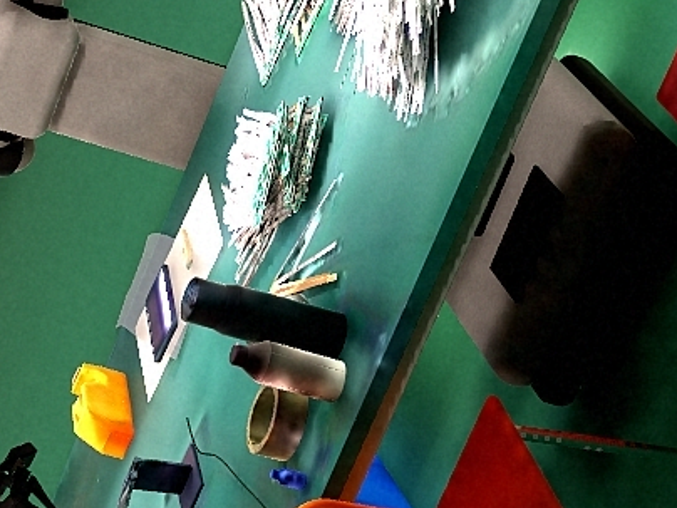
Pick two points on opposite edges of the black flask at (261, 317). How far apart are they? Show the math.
Physical span ≈ 21.4 cm
Opposite edges: (182, 297), (345, 340)
Span in the image = √((345 − 182)² + (340 − 297)²) = 169 px
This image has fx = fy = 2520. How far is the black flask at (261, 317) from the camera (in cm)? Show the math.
Distance from the camera = focal length × physical span / span in the image = 2520 × 21.4 / 169 = 319.1 cm
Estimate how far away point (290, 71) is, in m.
3.695
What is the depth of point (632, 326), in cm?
422.5
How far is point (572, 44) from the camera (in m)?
4.752
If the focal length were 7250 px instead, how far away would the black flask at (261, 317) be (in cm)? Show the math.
Distance from the camera = focal length × physical span / span in the image = 7250 × 21.4 / 169 = 918.0 cm
